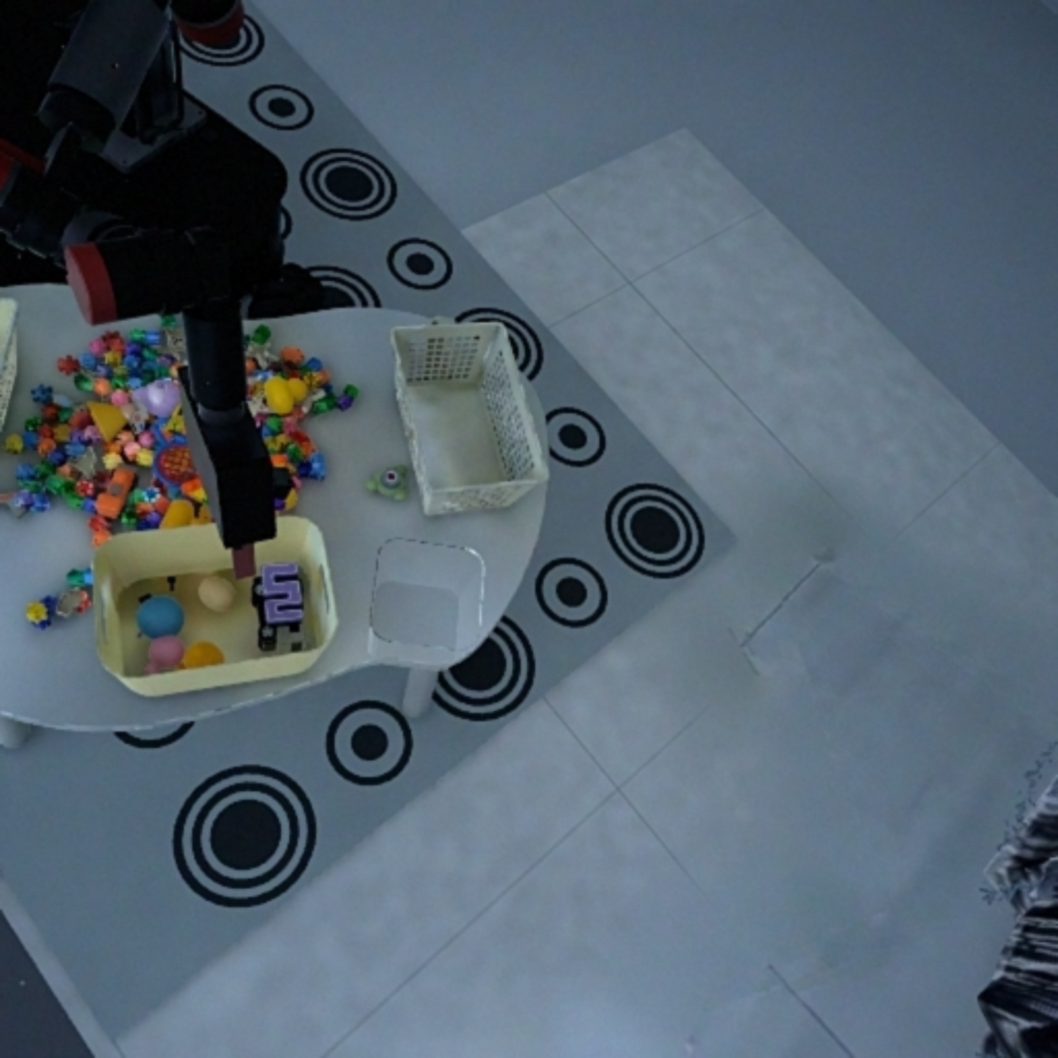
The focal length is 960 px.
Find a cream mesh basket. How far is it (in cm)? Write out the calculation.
Position in the image: (459, 430)
Opposite edges: (444, 314), (490, 507)
Apparent span = sqrt((490 - 444)**2 + (507 - 314)**2) = 198 px
Actual span ~ 25.8 cm
Depth = focal length * actual span / apparent span = 960 * 25.8 / 198 = 125.1 cm
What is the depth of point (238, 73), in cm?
213.1
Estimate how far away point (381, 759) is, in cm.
154.1
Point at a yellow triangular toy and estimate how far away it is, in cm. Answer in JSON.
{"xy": [108, 420], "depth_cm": 114.0}
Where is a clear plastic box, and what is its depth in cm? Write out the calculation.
Position in the image: (418, 581)
Opposite edges: (419, 669), (434, 543)
Apparent span = sqrt((434 - 419)**2 + (669 - 543)**2) = 127 px
Actual span ~ 14.7 cm
Depth = focal length * actual span / apparent span = 960 * 14.7 / 127 = 111.1 cm
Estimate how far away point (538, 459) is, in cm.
118.2
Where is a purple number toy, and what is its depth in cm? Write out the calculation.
Position in the image: (277, 600)
Opposite edges: (279, 564), (285, 625)
Apparent span = sqrt((285 - 279)**2 + (625 - 564)**2) = 61 px
Actual span ~ 7.2 cm
Depth = focal length * actual span / apparent span = 960 * 7.2 / 61 = 113.3 cm
